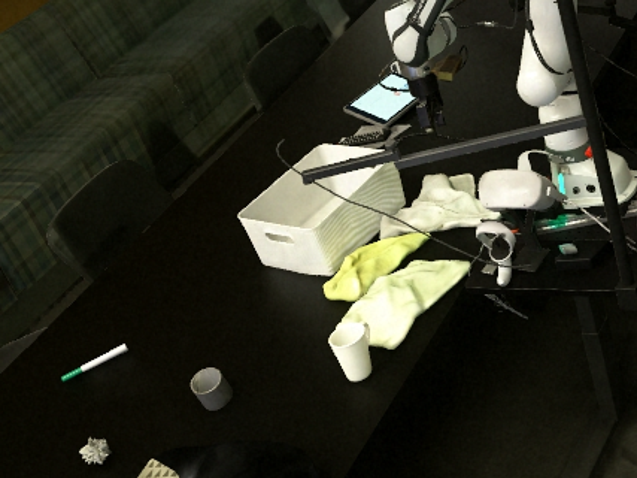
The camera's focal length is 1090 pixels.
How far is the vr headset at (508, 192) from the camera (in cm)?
251.4
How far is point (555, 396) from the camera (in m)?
3.342
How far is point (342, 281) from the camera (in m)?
2.772
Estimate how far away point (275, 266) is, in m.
3.008
